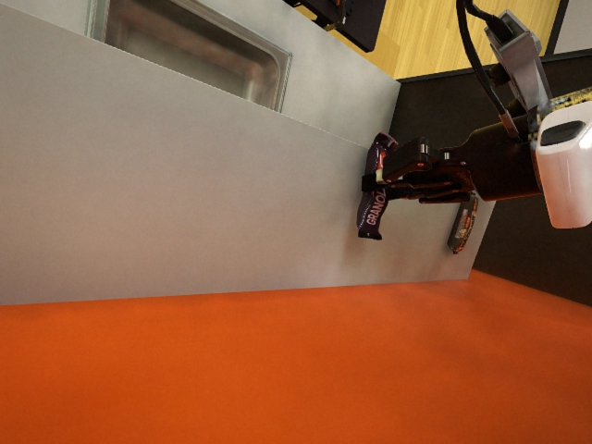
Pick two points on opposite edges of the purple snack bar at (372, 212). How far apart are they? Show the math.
True span ≈ 3.3 cm
Edges: (358, 210), (382, 214)
Span in pixels = √((382 − 358)² + (214 − 210)²) = 24 px
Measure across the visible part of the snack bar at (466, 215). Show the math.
True span ≈ 12.5 cm
Edges: (453, 253), (474, 193)
Span in pixels = √((474 − 453)² + (253 − 193)²) = 64 px
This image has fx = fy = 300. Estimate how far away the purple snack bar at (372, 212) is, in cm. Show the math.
Distance = focal length × true span / span in pixels = 300 × 3.3 / 24 = 41.2 cm
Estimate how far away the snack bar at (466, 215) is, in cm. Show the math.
Distance = focal length × true span / span in pixels = 300 × 12.5 / 64 = 58.6 cm
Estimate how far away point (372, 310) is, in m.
0.383
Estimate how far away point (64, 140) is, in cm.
21.9
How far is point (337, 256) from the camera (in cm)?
43.4
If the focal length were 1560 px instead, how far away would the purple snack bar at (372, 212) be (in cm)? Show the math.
Distance = focal length × true span / span in pixels = 1560 × 3.3 / 24 = 214.5 cm
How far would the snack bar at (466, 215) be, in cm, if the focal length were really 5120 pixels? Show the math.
Distance = focal length × true span / span in pixels = 5120 × 12.5 / 64 = 1000.0 cm
